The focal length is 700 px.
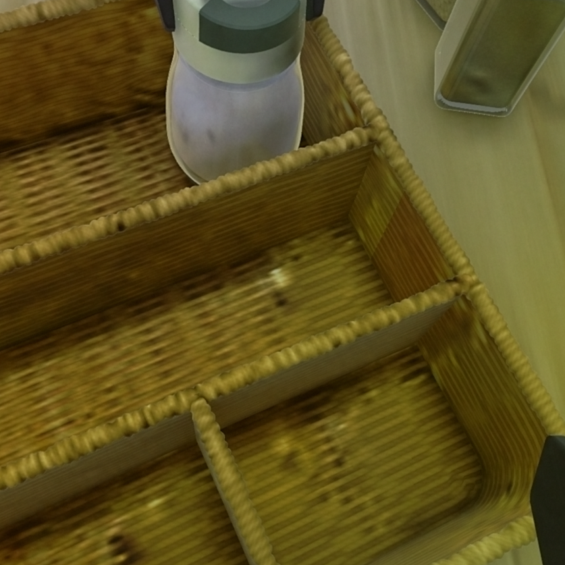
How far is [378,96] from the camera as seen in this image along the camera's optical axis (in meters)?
0.367

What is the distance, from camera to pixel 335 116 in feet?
0.977

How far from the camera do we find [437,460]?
0.293m

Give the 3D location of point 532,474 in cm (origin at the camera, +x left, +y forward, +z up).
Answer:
(-8.8, 24.4, -6.8)

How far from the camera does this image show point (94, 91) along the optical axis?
31.9 centimetres

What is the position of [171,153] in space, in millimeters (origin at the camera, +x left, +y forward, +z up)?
(53, 337, 62)

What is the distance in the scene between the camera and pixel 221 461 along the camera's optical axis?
21.3cm

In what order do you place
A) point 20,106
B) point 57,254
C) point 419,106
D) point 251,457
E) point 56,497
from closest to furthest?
point 57,254 → point 56,497 → point 251,457 → point 20,106 → point 419,106

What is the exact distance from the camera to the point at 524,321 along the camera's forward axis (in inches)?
12.88

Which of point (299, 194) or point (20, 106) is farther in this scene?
point (20, 106)

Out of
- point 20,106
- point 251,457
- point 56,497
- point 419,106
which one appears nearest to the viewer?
point 56,497

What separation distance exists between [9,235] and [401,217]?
17.4 centimetres

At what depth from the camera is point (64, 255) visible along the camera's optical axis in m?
0.243

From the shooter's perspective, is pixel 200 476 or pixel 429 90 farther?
pixel 429 90

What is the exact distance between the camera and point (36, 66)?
29.2cm

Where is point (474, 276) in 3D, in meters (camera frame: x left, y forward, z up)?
(-0.067, 0.244, 0.002)

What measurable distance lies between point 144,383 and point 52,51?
143 mm

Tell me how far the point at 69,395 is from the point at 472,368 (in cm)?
16.3

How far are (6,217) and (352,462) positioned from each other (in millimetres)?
188

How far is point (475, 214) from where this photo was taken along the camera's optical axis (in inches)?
13.63

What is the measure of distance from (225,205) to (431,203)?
0.076 m

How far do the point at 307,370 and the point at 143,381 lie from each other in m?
0.079

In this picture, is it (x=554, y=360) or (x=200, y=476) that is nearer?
(x=200, y=476)
